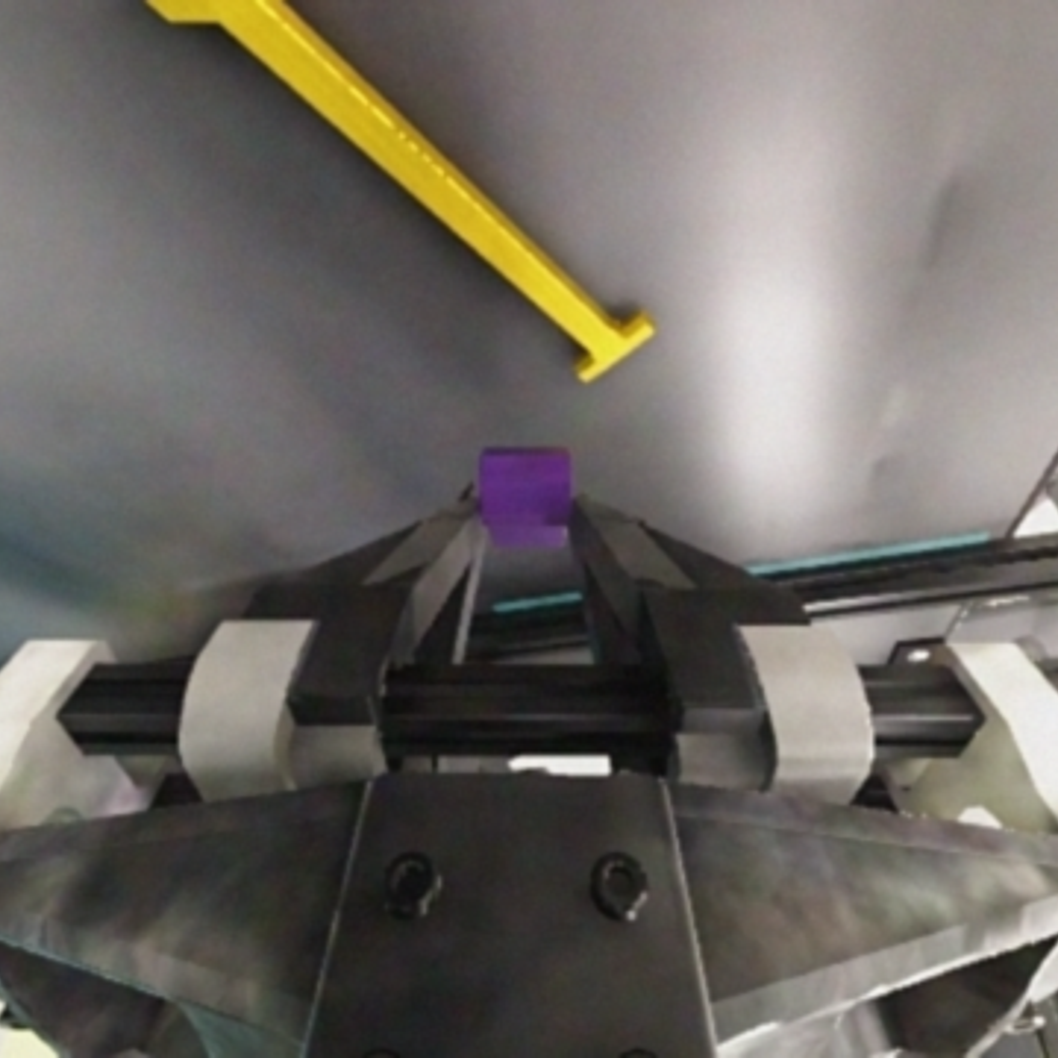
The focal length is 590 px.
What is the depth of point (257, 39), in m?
0.107
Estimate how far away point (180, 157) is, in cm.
13.0
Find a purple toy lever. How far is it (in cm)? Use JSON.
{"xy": [542, 480], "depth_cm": 14.0}
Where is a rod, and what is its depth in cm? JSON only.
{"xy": [548, 283], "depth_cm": 14.6}
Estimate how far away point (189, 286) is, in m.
0.155
